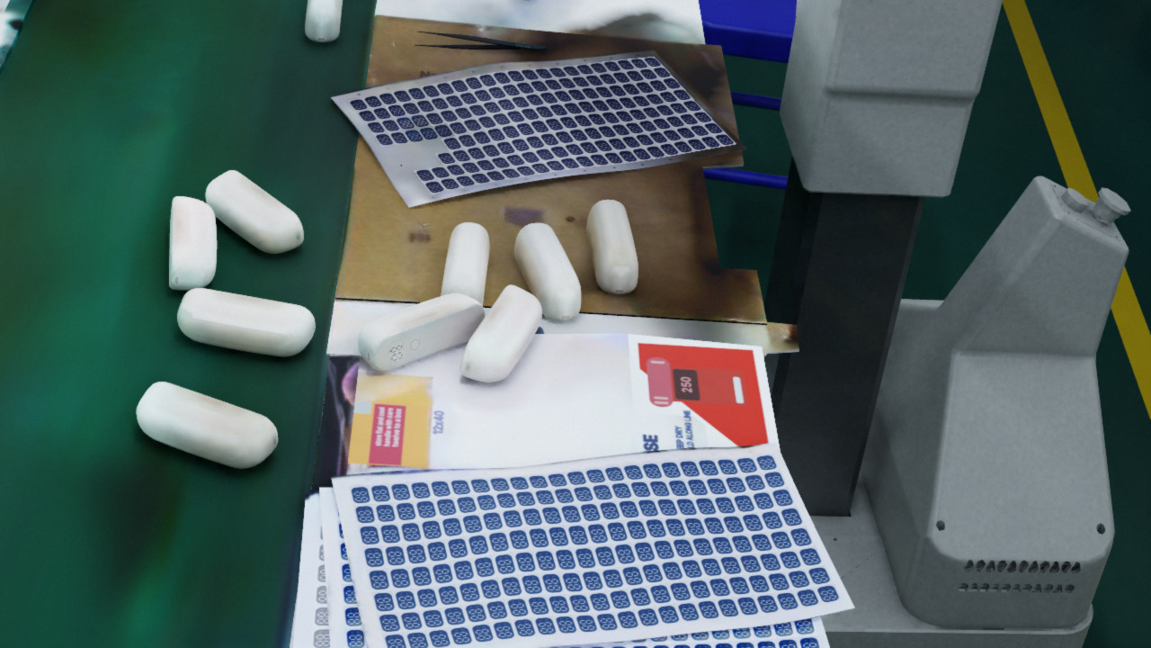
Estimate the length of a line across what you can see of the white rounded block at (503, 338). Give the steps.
Real span ≈ 4.2 cm
Edges: (480, 323), (523, 352)
Span in pixels = sqrt((523 - 480)^2 + (352 - 323)^2) = 52 px
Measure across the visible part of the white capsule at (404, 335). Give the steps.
Real span ≈ 10.9 cm
Edges: (359, 353), (482, 307)
Span in pixels = sqrt((482 - 359)^2 + (353 - 307)^2) = 131 px
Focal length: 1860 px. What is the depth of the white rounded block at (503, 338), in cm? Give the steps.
Distance = focal length * real span / span in pixels = 1860 * 4.2 / 52 = 150.2 cm
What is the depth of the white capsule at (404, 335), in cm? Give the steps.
Distance = focal length * real span / span in pixels = 1860 * 10.9 / 131 = 154.8 cm
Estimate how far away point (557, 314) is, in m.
1.55
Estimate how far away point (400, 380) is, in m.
1.47
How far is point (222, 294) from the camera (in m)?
1.48
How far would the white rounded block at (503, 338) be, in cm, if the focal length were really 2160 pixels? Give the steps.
Distance = focal length * real span / span in pixels = 2160 * 4.2 / 52 = 174.5 cm
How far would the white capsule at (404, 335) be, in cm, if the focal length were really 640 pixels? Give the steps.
Distance = focal length * real span / span in pixels = 640 * 10.9 / 131 = 53.3 cm
